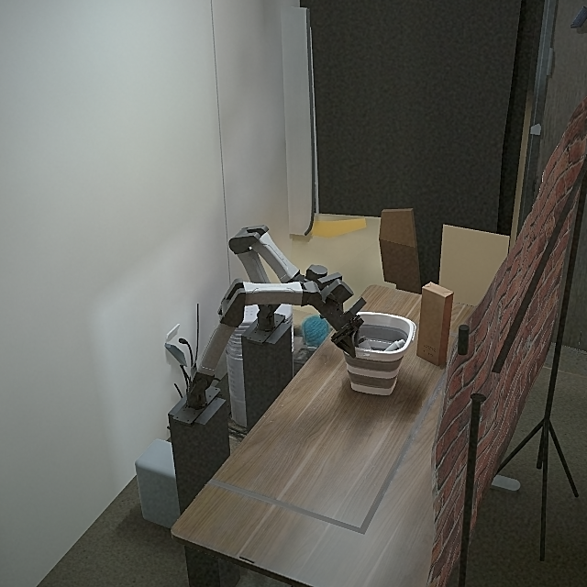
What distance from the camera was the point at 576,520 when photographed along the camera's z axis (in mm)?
3572

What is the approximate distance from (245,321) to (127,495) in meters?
0.904

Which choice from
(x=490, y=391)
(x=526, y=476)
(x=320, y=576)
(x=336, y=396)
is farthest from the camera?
(x=526, y=476)

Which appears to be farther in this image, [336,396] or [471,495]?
[336,396]

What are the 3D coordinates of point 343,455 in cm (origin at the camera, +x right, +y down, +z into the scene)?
(15.2, 49.2, 265.8)

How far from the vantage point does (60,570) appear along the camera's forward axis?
3.410 metres

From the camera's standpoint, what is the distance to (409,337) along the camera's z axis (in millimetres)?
2832

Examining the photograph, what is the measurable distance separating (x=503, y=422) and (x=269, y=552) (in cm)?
75.1

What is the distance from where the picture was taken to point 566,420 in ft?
13.500

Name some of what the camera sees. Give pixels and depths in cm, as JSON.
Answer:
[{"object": "brown cardboard packing box", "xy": [434, 312], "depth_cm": 295.4}]

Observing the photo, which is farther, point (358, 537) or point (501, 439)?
point (501, 439)

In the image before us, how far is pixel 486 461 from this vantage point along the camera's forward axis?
2.390 metres

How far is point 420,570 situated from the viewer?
2.273m

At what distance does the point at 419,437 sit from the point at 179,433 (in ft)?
2.573

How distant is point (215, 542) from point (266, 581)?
106.5 cm

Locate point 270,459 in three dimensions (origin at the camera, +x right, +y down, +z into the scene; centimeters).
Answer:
(-7.1, 50.2, 265.2)

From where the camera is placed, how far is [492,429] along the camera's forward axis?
2.262 m

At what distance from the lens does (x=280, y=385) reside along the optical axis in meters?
3.316
